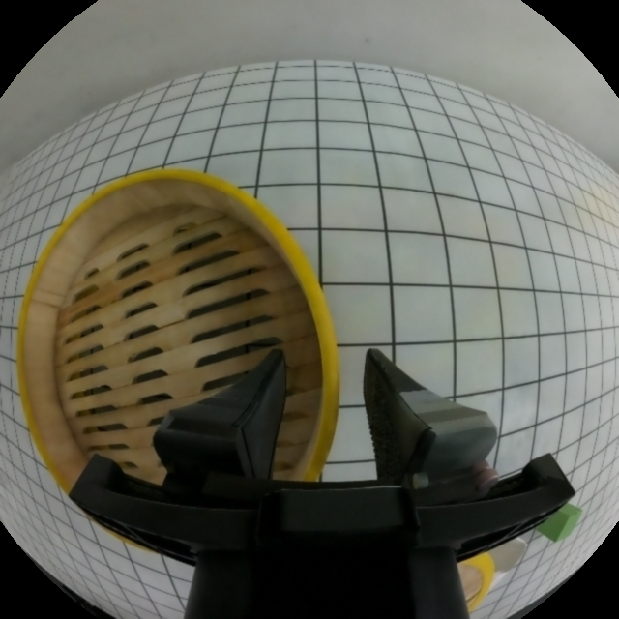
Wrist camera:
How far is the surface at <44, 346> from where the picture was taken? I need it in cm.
12.1
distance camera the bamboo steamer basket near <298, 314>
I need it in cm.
13.7
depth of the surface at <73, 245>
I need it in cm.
12.5
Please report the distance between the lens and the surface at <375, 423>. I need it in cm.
8.9
